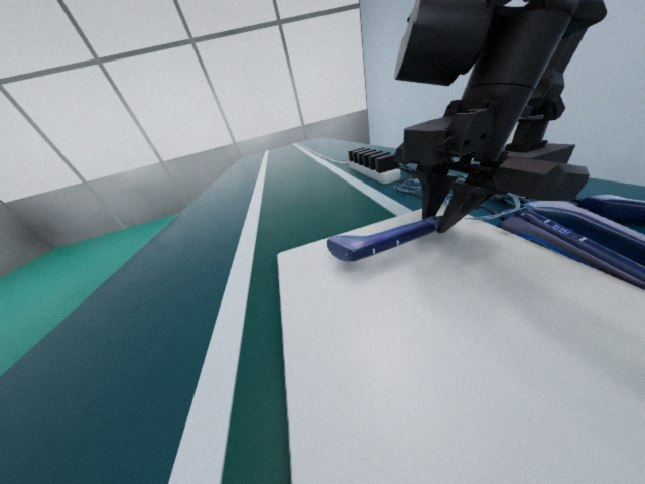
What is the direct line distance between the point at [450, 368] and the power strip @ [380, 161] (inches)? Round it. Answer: 20 in
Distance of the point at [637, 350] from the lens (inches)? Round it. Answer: 5 in
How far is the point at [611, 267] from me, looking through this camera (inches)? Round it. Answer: 7 in
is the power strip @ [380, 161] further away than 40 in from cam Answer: no
